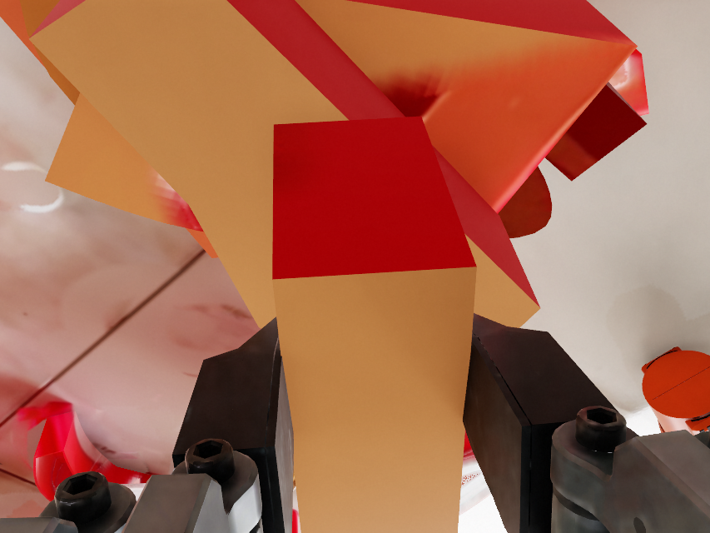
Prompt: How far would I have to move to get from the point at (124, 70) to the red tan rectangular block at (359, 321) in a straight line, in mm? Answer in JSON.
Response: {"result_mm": 79}

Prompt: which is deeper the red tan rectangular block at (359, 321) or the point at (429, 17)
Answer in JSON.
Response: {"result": "point at (429, 17)"}

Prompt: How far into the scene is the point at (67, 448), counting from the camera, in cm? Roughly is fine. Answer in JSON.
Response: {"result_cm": 54}

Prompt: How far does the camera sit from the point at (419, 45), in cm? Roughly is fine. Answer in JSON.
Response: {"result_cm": 19}

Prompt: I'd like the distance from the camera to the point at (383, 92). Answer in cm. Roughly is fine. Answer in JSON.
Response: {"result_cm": 19}

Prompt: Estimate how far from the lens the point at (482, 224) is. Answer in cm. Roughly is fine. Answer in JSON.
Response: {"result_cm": 20}

